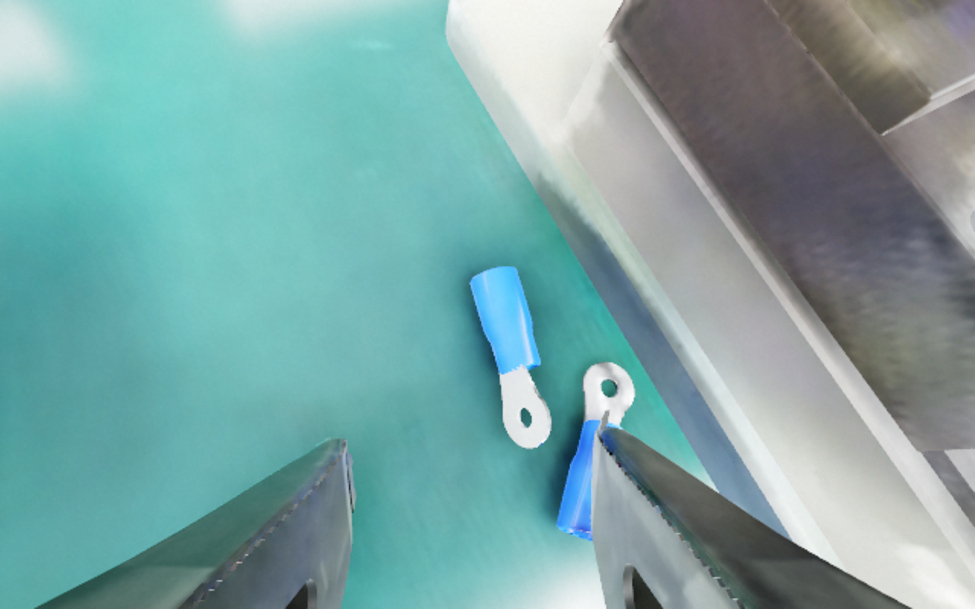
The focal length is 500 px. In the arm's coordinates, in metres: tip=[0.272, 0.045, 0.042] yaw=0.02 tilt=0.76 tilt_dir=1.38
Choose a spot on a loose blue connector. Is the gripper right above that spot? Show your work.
Loose blue connector: at (508, 334)
Spot straight below the gripper: (442, 471)
Gap right in the picture ≈ 0.014 m
Gap up in the picture ≈ 0.031 m
Picture right, in the arm's axes = (cos(yaw), sin(yaw)) = (cos(0.02), sin(0.02)) = (1.000, 0.020)
Picture up, in the arm's axes = (-sin(yaw), cos(yaw)) = (-0.020, 1.000)
Move = gap right × picture right + gap up × picture up = 0.014 × (1.000, 0.020) + 0.031 × (-0.020, 1.000) = (0.013, 0.031) m
Goal = tip + move = (0.272, 0.045) + (0.013, 0.031) = (0.285, 0.076) m
Length of the move = √(0.013² + 0.031²) = 0.034 m
Lined up (within 0.02 m)? 0.034 ≥ 0.02, so no
